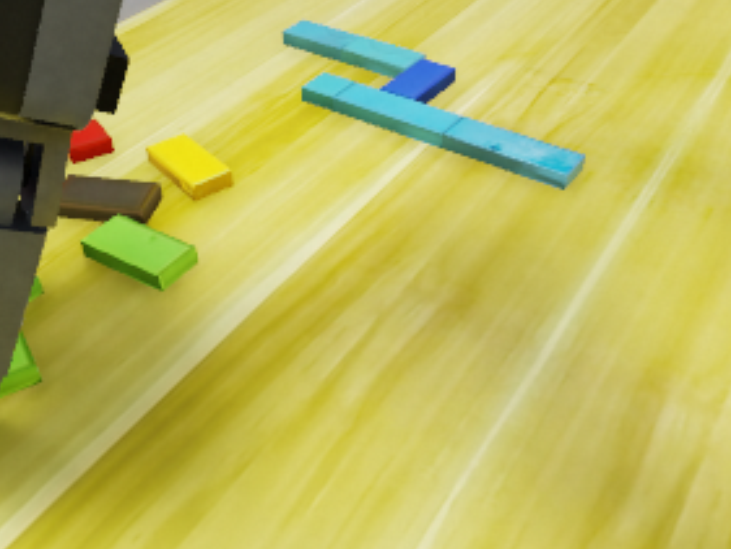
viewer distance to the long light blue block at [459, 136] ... 520 mm
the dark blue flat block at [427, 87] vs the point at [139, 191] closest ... the point at [139, 191]
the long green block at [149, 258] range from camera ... 422 mm
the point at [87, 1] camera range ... 221 mm
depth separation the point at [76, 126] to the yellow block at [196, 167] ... 248 mm
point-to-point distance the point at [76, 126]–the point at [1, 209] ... 40 mm
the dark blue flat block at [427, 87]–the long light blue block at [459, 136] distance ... 70 mm
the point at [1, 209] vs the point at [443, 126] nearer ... the point at [1, 209]
